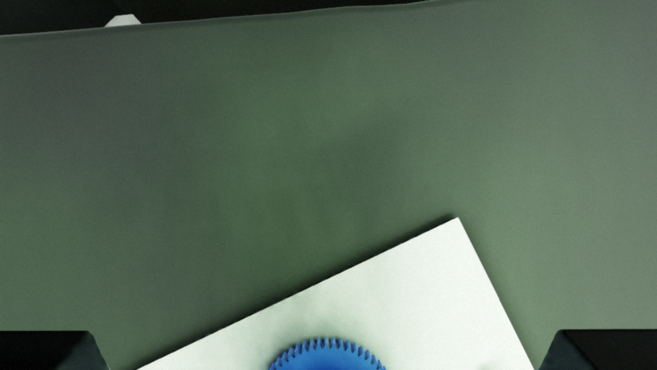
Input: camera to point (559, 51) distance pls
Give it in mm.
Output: Point (559, 51) sits about 183mm away.
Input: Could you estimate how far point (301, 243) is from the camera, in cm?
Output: Somewhere near 17.7cm.
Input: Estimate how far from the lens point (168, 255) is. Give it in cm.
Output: About 17.5cm from the camera.
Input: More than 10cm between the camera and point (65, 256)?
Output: Yep.
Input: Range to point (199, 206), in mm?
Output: Roughly 178mm.
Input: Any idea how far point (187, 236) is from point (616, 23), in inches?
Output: ~9.1in
